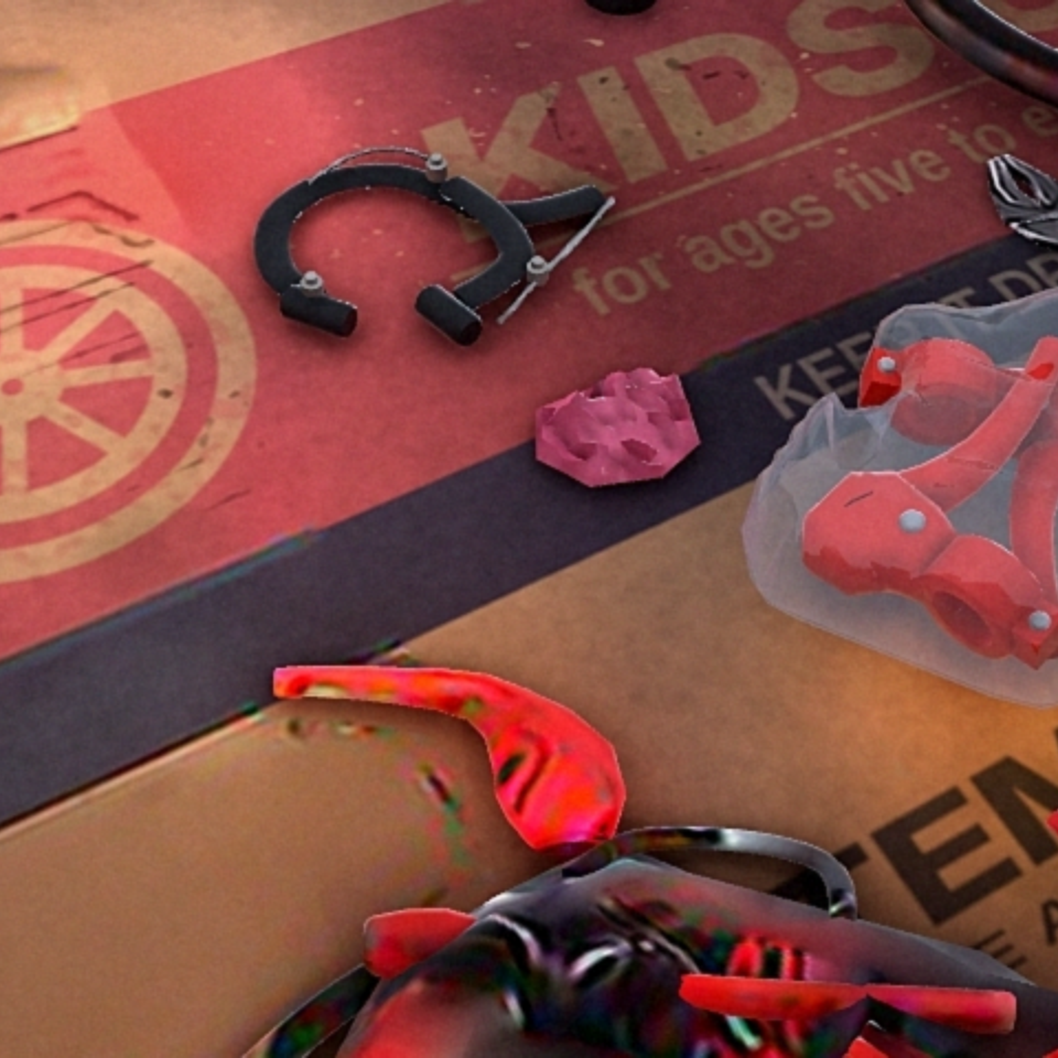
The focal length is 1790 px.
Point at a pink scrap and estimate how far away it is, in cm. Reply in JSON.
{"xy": [655, 435], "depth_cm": 61.3}
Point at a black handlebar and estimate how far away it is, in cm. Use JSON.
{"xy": [1045, 80], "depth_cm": 71.8}
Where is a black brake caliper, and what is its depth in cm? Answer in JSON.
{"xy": [272, 245], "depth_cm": 65.9}
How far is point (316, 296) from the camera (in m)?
0.64
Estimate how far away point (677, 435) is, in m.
0.61
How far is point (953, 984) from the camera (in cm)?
47.0
